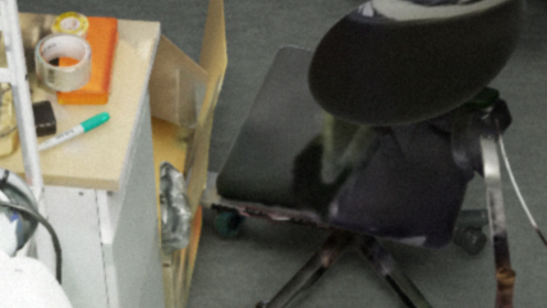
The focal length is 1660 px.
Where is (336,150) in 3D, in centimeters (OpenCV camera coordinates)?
(12.8, -0.8, 336.1)

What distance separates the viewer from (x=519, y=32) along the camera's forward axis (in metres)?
3.099

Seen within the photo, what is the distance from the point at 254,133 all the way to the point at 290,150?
0.289 ft

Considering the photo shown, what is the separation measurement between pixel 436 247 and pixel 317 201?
9.84 inches

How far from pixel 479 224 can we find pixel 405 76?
84.0cm

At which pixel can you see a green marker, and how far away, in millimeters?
[73,130], 2708 millimeters

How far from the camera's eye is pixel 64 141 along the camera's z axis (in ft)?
8.874

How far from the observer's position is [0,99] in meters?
2.771

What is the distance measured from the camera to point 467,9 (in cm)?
288.5

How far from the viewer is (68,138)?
8.877 ft

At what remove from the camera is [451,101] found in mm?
3132

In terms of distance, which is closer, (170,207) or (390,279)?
(170,207)

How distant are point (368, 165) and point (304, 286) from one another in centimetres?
38.1

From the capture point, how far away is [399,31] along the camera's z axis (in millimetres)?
2886

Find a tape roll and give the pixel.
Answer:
[51,77]

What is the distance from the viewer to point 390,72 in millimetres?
2979

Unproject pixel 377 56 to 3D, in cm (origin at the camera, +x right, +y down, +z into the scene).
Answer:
(18.5, -17.2, 293.6)

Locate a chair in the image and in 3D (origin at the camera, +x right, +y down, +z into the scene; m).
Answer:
[391,73], at (0.213, -0.145, 2.985)

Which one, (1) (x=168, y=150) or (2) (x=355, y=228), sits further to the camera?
(1) (x=168, y=150)

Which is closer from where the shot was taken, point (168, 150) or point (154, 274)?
point (154, 274)

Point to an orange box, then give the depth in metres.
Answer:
(97,30), 2.872 metres
